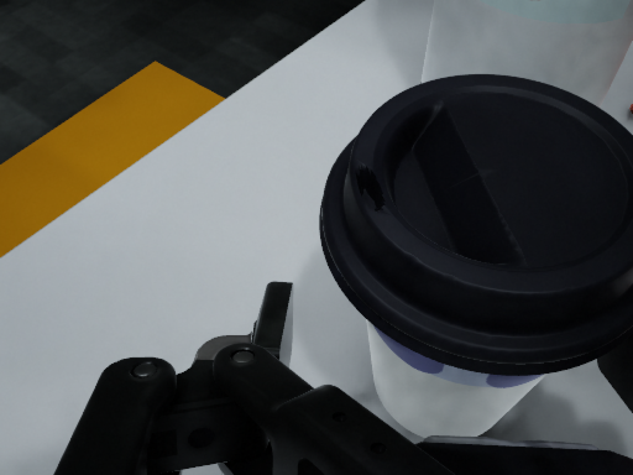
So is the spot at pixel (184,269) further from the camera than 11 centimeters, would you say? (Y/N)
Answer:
Y
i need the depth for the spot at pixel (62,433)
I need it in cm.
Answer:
20.4 centimeters
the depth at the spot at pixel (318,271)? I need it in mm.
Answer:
242 millimeters
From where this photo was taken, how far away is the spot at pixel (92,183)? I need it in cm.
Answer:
126.1 centimeters
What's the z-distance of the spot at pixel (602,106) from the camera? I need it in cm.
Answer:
29.9 centimeters
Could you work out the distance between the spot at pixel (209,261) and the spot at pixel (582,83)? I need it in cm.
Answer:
17.4 centimeters
